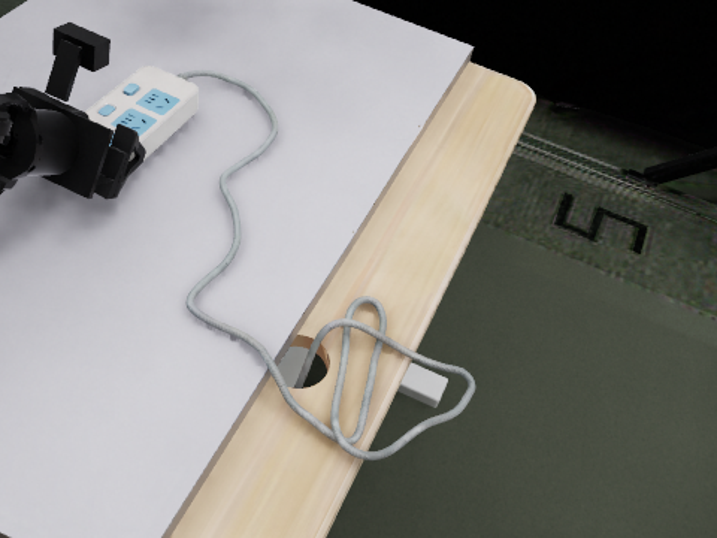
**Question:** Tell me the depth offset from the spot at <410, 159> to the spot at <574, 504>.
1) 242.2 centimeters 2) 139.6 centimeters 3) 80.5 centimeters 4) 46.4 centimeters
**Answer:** 4

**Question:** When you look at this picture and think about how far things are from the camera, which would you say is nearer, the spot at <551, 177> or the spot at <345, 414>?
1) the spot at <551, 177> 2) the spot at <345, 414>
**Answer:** 2

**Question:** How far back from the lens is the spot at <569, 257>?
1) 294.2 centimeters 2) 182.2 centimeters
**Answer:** 2

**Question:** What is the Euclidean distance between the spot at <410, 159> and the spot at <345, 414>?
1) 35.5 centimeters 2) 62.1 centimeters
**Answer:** 1

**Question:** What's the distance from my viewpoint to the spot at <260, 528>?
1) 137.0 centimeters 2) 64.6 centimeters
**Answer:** 2

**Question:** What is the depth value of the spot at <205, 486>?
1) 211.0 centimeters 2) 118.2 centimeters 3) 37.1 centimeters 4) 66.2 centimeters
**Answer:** 4

